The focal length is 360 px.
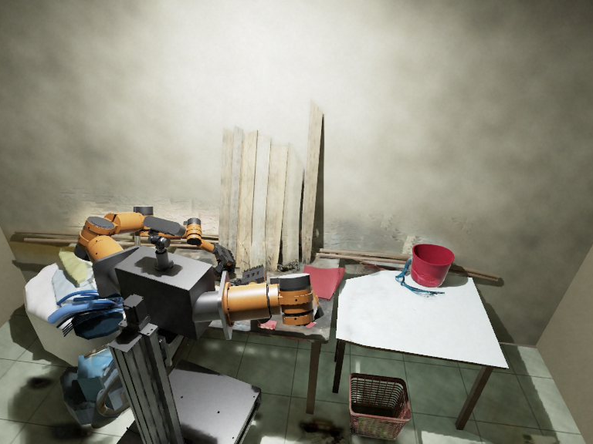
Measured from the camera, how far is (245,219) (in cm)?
223.3

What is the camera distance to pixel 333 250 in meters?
2.503

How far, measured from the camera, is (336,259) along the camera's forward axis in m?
2.460

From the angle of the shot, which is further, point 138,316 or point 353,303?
point 353,303

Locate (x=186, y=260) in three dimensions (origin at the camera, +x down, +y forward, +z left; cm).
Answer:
(15.3, 142.7, 43.3)

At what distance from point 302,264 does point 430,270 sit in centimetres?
80.6

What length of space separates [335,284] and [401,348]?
0.522m

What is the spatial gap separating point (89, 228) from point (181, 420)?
43.05 inches

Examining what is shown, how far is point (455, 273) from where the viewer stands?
8.330 feet

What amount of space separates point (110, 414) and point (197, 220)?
4.357 feet

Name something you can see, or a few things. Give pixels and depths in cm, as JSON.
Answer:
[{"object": "white sheet", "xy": [435, 327], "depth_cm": 206.5}, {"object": "pale plank", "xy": [261, 159], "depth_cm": 217.8}, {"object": "red basket", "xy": [371, 413], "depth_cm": 236.2}]

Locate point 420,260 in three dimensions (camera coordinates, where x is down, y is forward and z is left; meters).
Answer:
(0.237, 2.260, -0.770)

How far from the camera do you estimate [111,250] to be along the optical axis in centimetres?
154.6

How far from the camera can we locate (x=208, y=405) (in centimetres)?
196.2

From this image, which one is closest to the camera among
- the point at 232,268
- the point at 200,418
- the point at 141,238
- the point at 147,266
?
the point at 147,266

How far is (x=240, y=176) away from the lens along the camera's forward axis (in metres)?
2.227

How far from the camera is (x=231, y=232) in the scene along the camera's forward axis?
7.389ft

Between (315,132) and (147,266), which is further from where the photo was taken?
(315,132)
